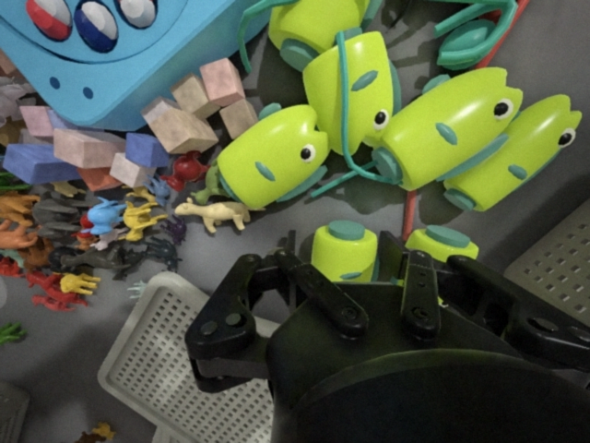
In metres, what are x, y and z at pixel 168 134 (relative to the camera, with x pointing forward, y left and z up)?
(0.116, 0.075, 0.052)

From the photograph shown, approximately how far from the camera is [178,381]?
211 millimetres

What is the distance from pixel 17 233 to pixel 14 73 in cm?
13.1

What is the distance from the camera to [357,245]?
5.35 inches

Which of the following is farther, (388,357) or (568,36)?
(568,36)

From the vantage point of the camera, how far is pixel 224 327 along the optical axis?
69 millimetres

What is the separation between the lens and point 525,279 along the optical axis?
0.157m

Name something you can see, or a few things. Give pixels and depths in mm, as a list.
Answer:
- small toy cube (183,91): 126 mm

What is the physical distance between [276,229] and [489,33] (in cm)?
18.4

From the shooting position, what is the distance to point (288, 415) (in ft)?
0.138

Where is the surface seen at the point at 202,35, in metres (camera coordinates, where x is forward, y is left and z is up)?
(0.106, 0.050, 0.101)

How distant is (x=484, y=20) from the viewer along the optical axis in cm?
11.4

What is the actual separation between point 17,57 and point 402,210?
10.54 inches

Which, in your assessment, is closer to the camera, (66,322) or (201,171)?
(201,171)

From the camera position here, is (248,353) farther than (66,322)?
No

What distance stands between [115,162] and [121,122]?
3.0cm

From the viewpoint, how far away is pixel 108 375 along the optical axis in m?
0.222

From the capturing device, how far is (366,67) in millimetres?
103
